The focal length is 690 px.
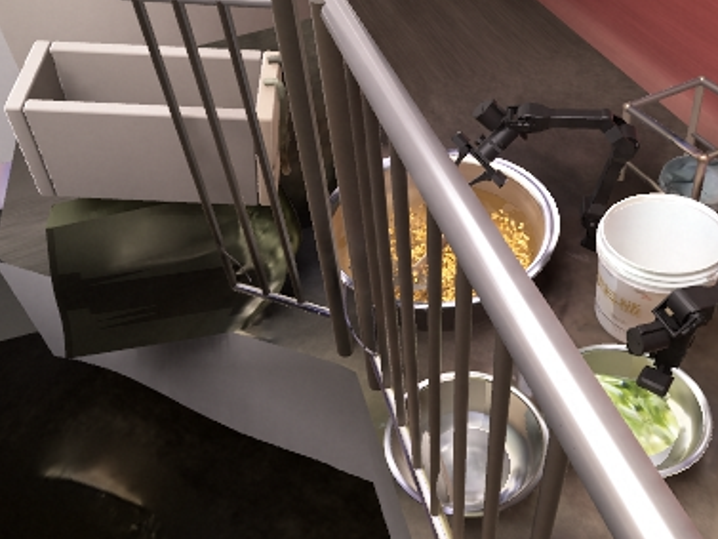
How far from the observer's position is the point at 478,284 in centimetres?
62.4

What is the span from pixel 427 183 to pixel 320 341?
126.2 cm

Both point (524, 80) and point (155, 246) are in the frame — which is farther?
point (524, 80)

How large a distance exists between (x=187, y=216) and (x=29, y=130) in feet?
1.49

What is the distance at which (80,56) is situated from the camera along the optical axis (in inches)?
65.70

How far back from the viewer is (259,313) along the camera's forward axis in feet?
6.70

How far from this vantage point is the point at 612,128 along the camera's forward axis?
69.06 inches

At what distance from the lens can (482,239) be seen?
643 mm

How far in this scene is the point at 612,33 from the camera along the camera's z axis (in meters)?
2.83

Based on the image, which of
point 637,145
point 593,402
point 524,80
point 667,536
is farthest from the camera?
point 524,80

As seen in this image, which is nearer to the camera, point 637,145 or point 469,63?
point 637,145

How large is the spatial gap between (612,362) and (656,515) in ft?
4.35

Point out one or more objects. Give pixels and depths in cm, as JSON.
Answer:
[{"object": "steel railing", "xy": [604, 473], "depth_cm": 47.8}]

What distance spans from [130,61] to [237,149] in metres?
0.37

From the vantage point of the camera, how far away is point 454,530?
1186 millimetres

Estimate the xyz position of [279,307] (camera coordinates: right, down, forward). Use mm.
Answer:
(-240, 113, 2050)

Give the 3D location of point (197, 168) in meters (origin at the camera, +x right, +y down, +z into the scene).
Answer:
(-0.385, -0.239, 1.612)

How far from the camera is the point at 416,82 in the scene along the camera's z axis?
283.5 cm
